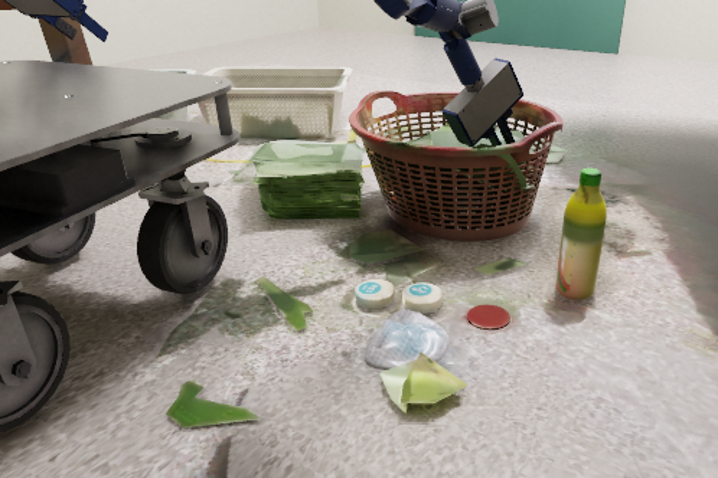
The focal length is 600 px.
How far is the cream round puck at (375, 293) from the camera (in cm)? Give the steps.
Real size: about 6.9 cm
Edge pixels: (355, 293), (395, 293)
Size in pixels = 395 - 355 = 40 px
Distance from the camera = focal length * real size / size in pixels = 600 * 6.9 / 40 = 103.5 cm
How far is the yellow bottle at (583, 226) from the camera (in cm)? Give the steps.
Real size: about 20.4 cm
Edge pixels: (573, 299), (589, 185)
Size in pixels = sqrt((589 - 573)^2 + (299 - 185)^2) = 115 px
Distance from the camera = focal length * real size / size in pixels = 600 * 20.4 / 115 = 106.4 cm
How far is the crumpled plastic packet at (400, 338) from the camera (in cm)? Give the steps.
Real size: about 12.4 cm
Edge pixels: (367, 343), (445, 332)
Size in pixels = sqrt((445 - 367)^2 + (343 - 332)^2) = 79 px
Distance from the camera = focal length * real size / size in pixels = 600 * 12.4 / 79 = 94.2 cm
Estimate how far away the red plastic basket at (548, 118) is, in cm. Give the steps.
Real size: about 36.4 cm
Edge pixels: (367, 156), (542, 176)
Size in pixels = sqrt((542 - 367)^2 + (176 - 156)^2) = 176 px
Distance from the camera = focal length * real size / size in pixels = 600 * 36.4 / 176 = 124.1 cm
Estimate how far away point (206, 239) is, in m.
1.015
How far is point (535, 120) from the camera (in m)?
1.377
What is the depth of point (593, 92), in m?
2.465
